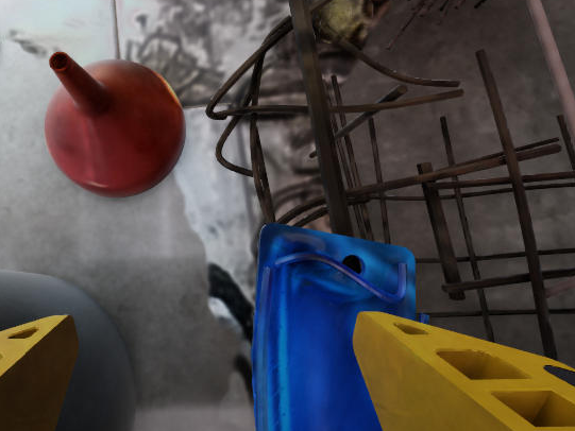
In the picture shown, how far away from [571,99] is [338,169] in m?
0.117

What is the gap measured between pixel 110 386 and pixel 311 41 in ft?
0.831

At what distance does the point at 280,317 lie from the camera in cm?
13.0

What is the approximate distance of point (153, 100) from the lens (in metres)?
0.279

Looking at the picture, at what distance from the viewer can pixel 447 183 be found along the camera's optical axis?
208mm

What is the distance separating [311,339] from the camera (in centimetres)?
14.2

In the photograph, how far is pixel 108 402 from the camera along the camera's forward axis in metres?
0.199

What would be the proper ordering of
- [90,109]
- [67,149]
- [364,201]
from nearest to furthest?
[364,201], [90,109], [67,149]

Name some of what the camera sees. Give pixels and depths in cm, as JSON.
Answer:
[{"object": "red funnel", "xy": [112, 120], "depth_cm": 24.7}]

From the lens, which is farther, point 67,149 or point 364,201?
point 67,149

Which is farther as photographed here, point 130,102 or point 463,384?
point 130,102

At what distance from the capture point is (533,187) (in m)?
0.376

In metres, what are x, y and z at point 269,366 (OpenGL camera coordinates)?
(-0.010, -0.054, -0.123)

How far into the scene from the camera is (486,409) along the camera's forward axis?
0.063 m

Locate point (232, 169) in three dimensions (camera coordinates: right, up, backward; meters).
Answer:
(-0.045, 0.035, -0.227)

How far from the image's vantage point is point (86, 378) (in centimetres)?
17.8

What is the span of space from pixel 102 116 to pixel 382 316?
261mm

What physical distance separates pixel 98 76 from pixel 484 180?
0.298 metres
